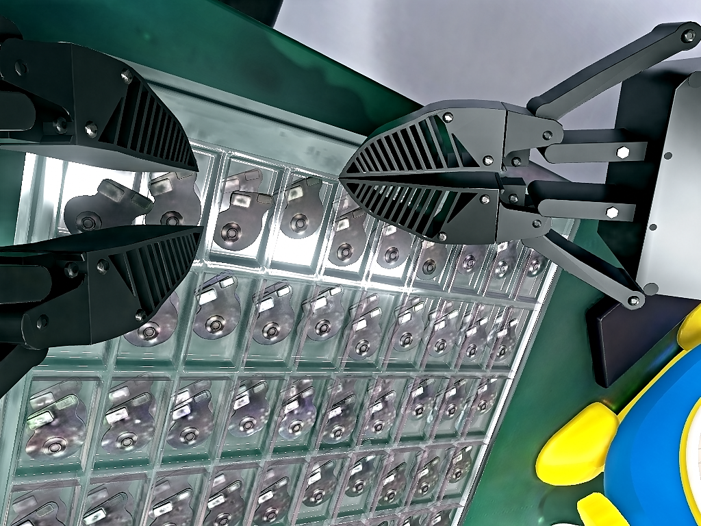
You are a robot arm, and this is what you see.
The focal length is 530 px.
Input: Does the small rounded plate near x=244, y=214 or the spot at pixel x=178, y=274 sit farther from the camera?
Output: small rounded plate near x=244, y=214
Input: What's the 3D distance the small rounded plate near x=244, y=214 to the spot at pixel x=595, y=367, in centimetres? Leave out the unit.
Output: 30.7
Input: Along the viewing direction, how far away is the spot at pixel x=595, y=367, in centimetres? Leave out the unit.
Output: 39.6
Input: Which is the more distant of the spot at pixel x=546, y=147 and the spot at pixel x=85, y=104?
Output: spot at pixel x=546, y=147
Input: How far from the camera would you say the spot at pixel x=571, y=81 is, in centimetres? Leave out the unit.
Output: 19.2
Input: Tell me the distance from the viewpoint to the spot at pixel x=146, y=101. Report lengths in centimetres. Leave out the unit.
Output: 14.6
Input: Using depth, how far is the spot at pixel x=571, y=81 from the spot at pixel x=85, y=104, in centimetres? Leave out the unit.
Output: 16.1
